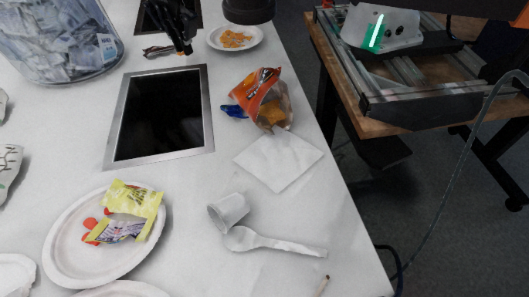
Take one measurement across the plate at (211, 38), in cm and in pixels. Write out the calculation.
Physical size ≈ 15.0 cm
Edges: (206, 37), (263, 37)
Size in the image = 263 − 206 = 57 px
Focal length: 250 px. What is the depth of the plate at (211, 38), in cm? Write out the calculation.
Depth = focal length × physical size / size in the image = 250 × 15.0 / 57 = 65.8 cm
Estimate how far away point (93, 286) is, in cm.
29.8
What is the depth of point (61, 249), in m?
0.33
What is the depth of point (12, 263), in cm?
32.4
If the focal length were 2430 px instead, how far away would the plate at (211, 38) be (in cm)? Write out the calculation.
Depth = focal length × physical size / size in the image = 2430 × 15.0 / 57 = 639.5 cm
